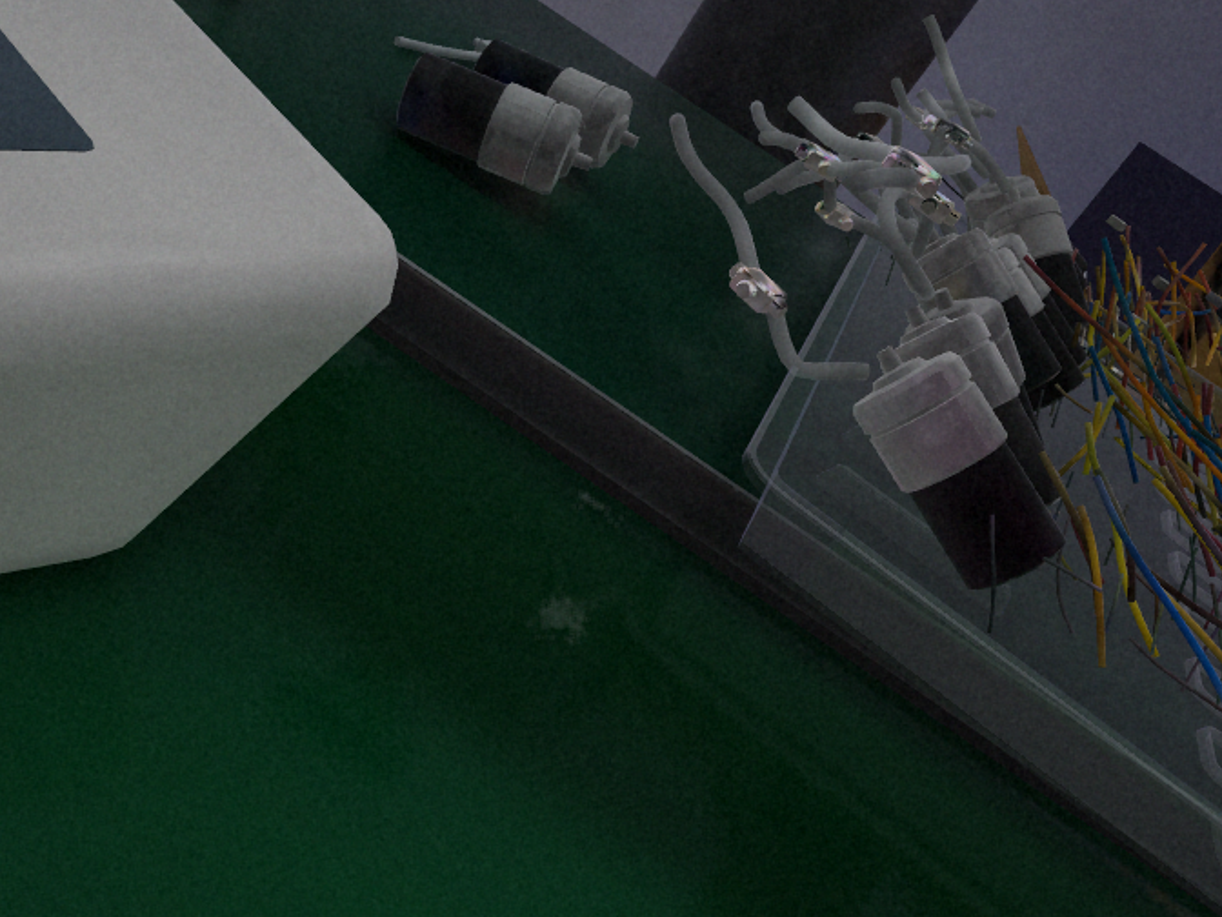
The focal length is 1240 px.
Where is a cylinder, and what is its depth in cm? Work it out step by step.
Pixel: (533, 122)
Edge pixels: (404, 89), (590, 163)
Span in pixels = sqrt((590 - 404)^2 + (163 - 89)^2) = 200 px
Actual span: about 6.0 cm
Distance = focal length * actual span / span in pixels = 1240 * 6.0 / 200 = 37.2 cm
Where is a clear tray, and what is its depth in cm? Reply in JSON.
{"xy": [1219, 626], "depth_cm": 28.9}
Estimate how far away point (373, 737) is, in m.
0.19
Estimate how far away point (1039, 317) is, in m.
0.41
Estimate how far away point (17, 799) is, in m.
0.15
